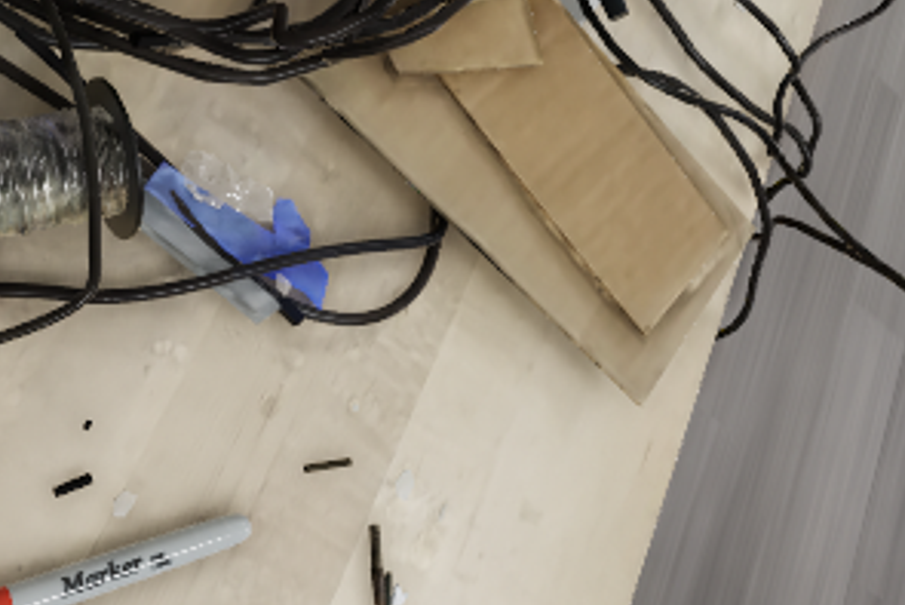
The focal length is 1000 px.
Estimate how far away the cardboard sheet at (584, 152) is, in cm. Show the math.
Real span ≈ 12.1 cm
Edge pixels: (517, 67), (686, 283)
Span in the image = √((686 - 517)² + (283 - 67)²) = 274 px
Distance = focal length × real span / span in the image = 1000 × 12.1 / 274 = 44.2 cm
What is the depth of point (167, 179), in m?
0.366
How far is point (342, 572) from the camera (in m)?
0.381
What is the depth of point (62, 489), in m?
0.335
